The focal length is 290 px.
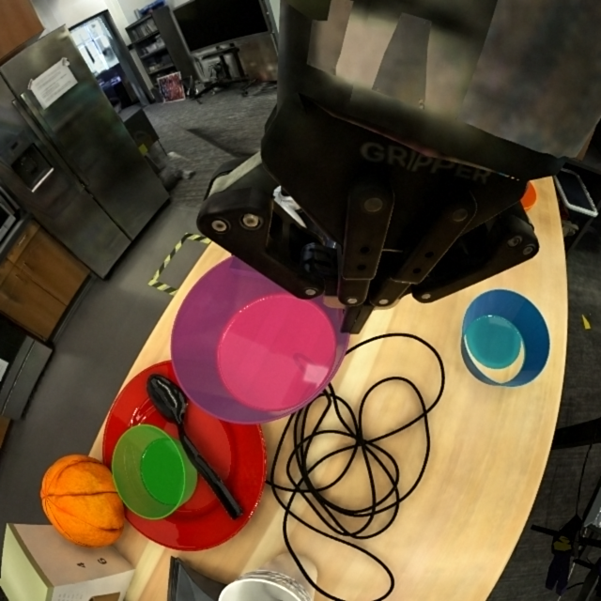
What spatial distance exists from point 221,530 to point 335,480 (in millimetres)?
146

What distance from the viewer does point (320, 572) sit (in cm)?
22.9

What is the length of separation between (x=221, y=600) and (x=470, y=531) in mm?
265

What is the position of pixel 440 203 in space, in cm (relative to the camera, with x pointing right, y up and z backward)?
(3.8, 2.6, -7.0)

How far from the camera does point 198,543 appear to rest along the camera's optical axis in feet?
0.81

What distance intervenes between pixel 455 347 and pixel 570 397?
4.497ft

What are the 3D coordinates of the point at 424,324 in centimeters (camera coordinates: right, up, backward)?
(15.8, -3.0, -35.0)

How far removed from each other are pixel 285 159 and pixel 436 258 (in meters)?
0.06

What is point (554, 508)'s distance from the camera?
2.397 ft

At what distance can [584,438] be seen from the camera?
1.547 ft

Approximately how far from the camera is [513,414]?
26.8 cm

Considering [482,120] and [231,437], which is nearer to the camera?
[482,120]

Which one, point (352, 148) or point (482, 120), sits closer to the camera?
point (482, 120)

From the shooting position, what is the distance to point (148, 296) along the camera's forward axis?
1836 millimetres

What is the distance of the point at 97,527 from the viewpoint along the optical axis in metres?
0.22

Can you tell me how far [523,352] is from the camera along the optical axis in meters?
0.30

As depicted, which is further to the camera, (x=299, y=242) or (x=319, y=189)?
(x=299, y=242)
